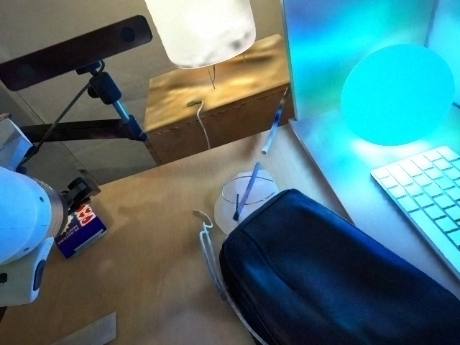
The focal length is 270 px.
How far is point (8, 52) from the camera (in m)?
1.147
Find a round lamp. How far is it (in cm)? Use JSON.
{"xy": [402, 76], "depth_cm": 33.8}
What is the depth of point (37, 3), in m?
1.053
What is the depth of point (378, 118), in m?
0.363
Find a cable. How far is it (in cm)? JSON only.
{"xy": [223, 298], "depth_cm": 30.5}
